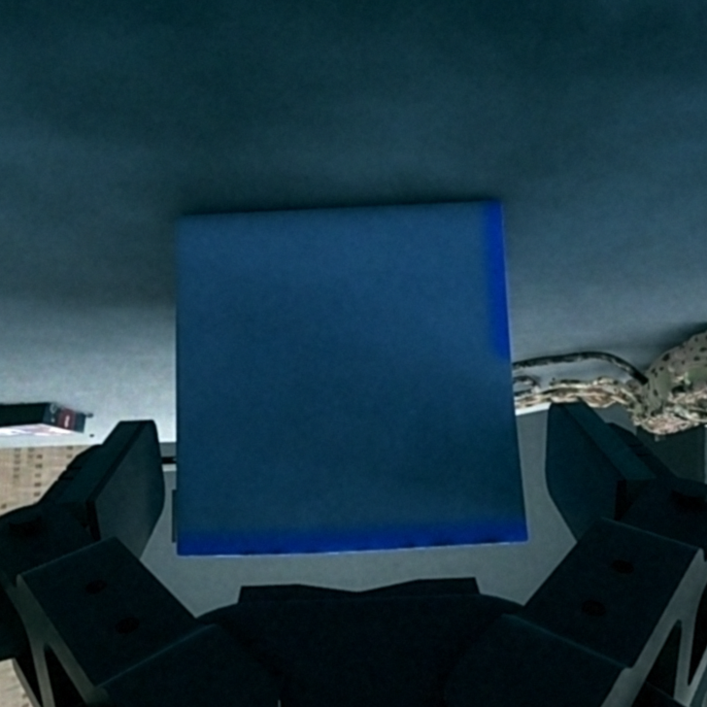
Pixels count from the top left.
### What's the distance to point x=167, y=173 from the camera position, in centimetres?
12.4 centimetres

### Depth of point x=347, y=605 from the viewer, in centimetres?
8.3 centimetres

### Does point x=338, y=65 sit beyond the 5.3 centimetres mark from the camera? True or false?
True

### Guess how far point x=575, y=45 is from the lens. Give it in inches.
3.7 inches

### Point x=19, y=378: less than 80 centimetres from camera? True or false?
True

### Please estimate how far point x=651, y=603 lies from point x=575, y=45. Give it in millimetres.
73 millimetres

